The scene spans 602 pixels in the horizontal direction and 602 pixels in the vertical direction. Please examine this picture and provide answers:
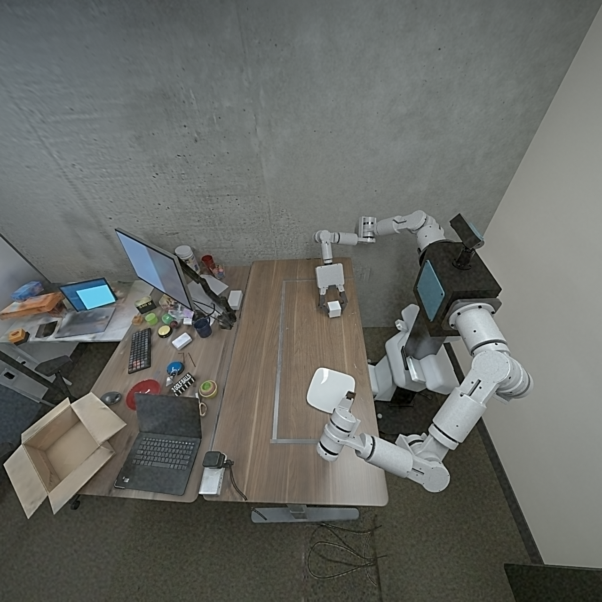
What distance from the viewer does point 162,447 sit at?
4.101 ft

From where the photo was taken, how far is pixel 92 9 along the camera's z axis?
3.685 feet

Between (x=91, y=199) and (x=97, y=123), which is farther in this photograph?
(x=91, y=199)

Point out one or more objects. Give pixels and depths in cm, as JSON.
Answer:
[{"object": "black keyboard", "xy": [139, 359], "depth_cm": 157.2}, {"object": "open cardboard box", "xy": [78, 430], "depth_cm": 133.1}, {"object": "black laptop", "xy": [159, 464], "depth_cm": 120.3}, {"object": "white power strip", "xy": [215, 482], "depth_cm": 107.1}, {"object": "computer monitor", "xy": [158, 260], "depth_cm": 154.6}]

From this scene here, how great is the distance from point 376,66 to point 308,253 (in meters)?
1.098

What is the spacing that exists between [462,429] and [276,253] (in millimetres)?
1574

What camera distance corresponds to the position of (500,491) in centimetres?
173.6

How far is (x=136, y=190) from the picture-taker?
1.694m

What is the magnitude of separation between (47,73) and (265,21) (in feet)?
3.478

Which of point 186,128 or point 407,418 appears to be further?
point 407,418

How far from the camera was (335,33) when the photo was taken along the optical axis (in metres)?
1.156

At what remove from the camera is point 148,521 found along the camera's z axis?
1.736 metres

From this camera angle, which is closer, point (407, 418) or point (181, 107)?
point (181, 107)

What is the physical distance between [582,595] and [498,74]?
218.5cm

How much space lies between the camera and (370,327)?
2650 millimetres

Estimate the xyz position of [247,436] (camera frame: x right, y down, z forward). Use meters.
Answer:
(-0.242, 0.610, 1.224)

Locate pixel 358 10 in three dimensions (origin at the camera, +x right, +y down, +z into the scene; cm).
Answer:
(23.4, -117.8, 110.5)

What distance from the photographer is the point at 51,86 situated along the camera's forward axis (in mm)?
1316
